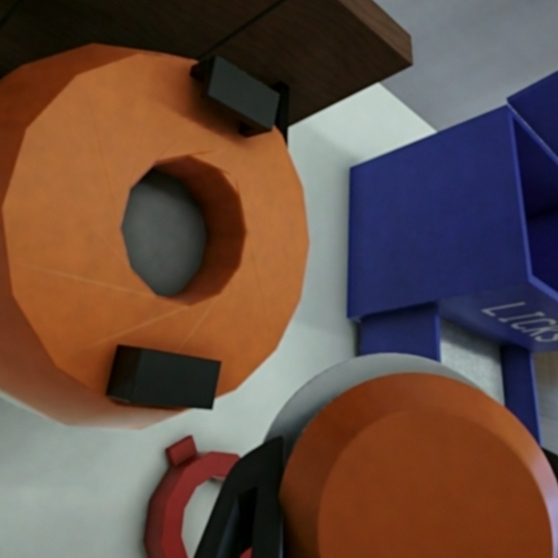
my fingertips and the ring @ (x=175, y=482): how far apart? 8.2 inches
